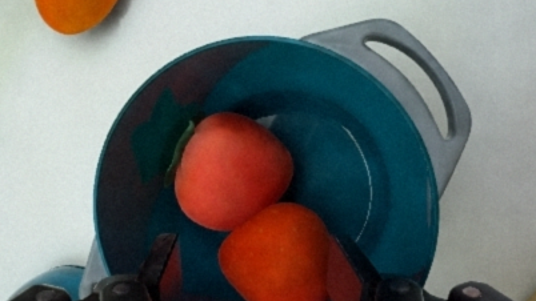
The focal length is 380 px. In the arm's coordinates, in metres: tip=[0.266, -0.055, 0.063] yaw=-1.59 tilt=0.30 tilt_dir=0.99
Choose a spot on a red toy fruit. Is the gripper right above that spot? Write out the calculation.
Red toy fruit: pixel (272, 264)
Where the gripper would land: (262, 246)
Gap right in the picture ~ 0.004 m
Gap up in the picture ~ -0.006 m
Picture right, in the arm's axes = (cos(yaw), sin(yaw)) = (cos(-1.59), sin(-1.59)) = (-0.019, -1.000)
Picture up, in the arm's axes = (-sin(yaw), cos(yaw)) = (1.000, -0.019)
Move = gap right * picture right + gap up * picture up = 0.004 * (-0.019, -1.000) + (-0.006) * (1.000, -0.019) = (-0.006, -0.004) m
New position = tip + move = (0.266, -0.055) + (-0.006, -0.004) = (0.260, -0.059) m
Distance to move = sqrt((-0.006)**2 + (-0.004)**2) = 0.007 m
Lined up (within 0.02 m)? 0.007 < 0.02, so yes
